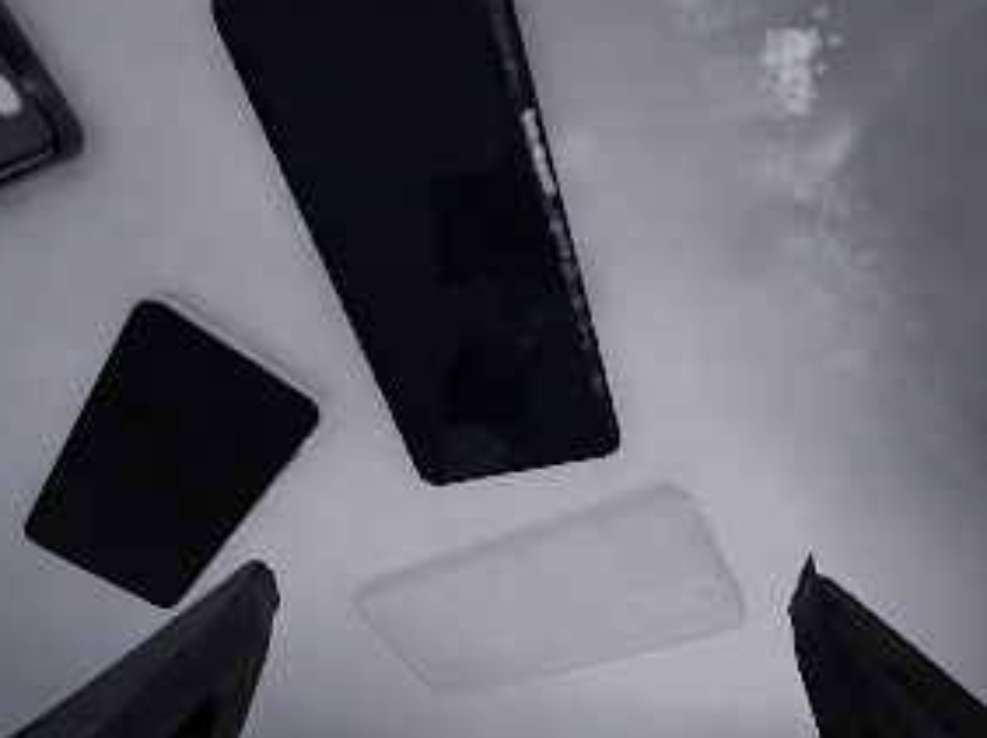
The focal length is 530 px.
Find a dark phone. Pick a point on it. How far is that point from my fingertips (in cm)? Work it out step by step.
Where the fingertips would meet: at (531, 592), depth ≈ 9.5 cm
Dark phone: at (404, 82), depth ≈ 13.6 cm
Forward = object depth - fingertip depth = 13.6 - 9.5 = 4.1 cm
Right of the fingertips ≈ -3.1 cm
Down from the fingertips ≈ -11.0 cm
Straight-line distance = √(forward² + right² + down²) = √(4.1² + (-3.1)² + (-11.0)²) = 12.1 cm
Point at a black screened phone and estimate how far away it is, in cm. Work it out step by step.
Location: (225, 417)
Edges: (84, 409), (265, 499)
Span in the image = √((265 - 84)² + (499 - 409)²) = 202 px
Physical span ≈ 7.1 cm
Depth = focal length × physical span / span in the image = 530 × 7.1 / 202 = 18.6 cm
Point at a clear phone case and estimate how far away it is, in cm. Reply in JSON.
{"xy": [652, 564], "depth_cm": 21.0}
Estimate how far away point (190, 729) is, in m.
0.08
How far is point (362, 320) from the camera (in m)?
0.17
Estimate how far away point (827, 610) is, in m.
0.08
